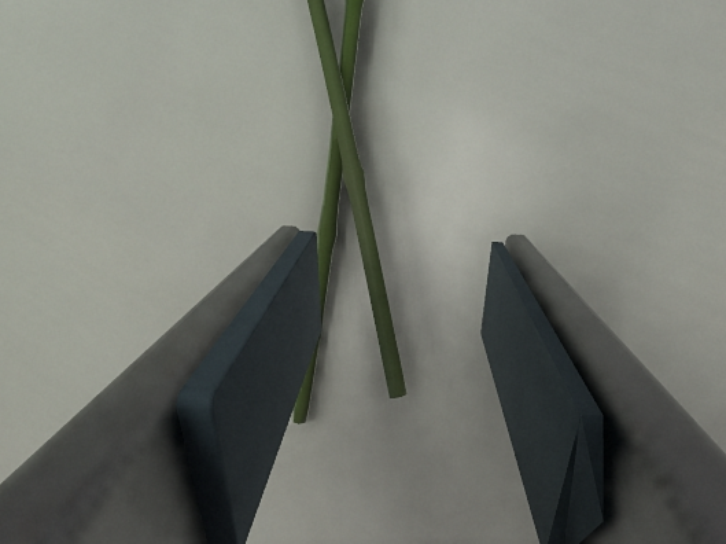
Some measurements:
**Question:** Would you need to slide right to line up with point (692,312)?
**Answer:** Yes

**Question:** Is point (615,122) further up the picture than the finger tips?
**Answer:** Yes.

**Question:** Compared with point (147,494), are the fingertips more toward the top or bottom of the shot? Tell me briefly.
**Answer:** The fingertips are closer to the top edge than point (147,494).

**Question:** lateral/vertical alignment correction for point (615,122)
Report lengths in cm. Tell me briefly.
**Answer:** Go 6.3 centimetres right and 2.5 centimetres up.

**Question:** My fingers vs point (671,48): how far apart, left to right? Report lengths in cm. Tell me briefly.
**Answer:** 7.8 centimetres right, approximately.

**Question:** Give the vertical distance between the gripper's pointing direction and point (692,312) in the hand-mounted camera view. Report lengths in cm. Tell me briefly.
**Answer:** About 2.4 centimetres down.

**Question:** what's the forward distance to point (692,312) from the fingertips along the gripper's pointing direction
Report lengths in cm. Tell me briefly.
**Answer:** Around 2.9 centimetres to go.

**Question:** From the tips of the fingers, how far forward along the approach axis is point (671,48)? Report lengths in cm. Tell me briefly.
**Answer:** Approx. 6.1 centimetres.

